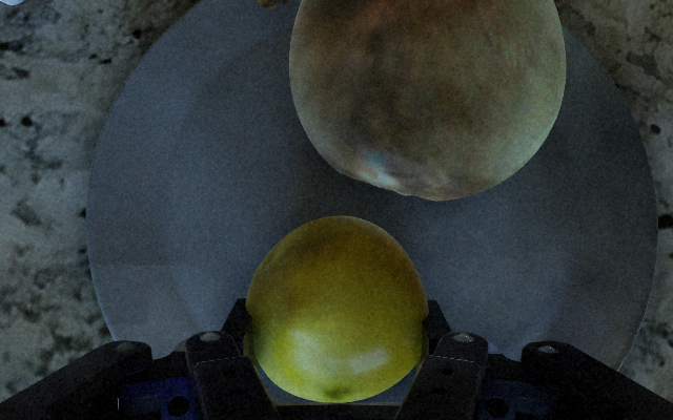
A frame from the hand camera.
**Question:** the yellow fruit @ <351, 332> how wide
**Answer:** Roughly 5.2 cm.

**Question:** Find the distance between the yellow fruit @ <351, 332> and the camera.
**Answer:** Roughly 15.5 cm.

